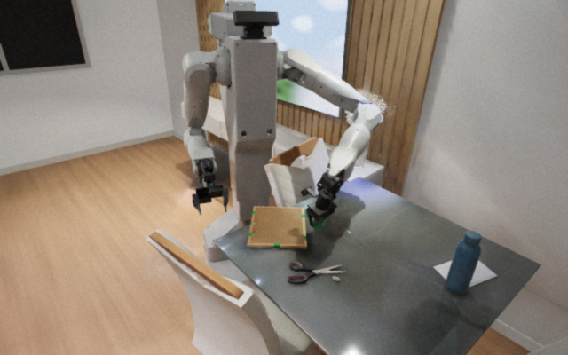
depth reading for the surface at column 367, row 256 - 129 centimetres
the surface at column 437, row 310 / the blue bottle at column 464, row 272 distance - 14 centimetres
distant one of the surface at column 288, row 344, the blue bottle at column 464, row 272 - the surface at column 288, row 344
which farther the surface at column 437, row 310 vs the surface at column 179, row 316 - the surface at column 179, row 316
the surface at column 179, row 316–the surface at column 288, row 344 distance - 93 centimetres
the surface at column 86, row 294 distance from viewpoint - 213 centimetres
